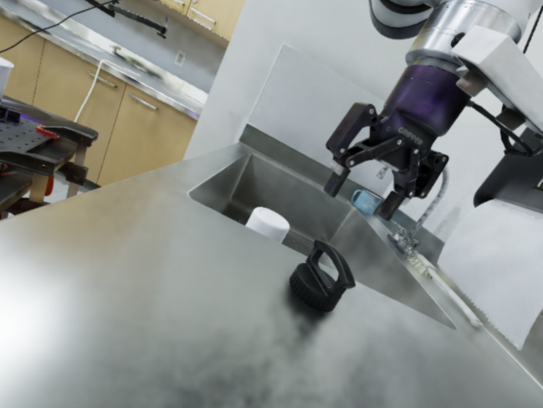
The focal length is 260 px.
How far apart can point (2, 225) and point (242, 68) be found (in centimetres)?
113.4

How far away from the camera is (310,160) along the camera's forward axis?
123.2cm

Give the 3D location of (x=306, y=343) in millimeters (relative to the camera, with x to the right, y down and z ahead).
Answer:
(35, 137, 249)

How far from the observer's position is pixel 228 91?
3.888 feet

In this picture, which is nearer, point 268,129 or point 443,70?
point 443,70

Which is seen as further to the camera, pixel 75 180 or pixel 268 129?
pixel 268 129

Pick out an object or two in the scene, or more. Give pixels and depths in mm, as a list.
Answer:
- paper towel (489, 251): 398 mm
- blue mug (366, 200): 1176 mm
- cabinet door (61, 78): 1518 mm
- black lid (315, 290): 304 mm
- white dish brush (417, 262): 745 mm

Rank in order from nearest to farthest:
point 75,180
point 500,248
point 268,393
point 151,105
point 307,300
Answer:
point 268,393
point 307,300
point 500,248
point 75,180
point 151,105

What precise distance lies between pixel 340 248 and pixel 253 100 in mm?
775

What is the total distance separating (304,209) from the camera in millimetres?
1225

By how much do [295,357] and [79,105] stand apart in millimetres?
1896

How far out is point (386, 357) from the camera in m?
0.291

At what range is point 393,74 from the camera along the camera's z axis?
112.4 centimetres

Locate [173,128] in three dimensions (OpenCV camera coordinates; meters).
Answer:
(-0.572, -0.441, 1.527)

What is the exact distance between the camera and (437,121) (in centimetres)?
25.9

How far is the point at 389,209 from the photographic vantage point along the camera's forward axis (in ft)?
1.096

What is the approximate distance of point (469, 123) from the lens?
92.2cm
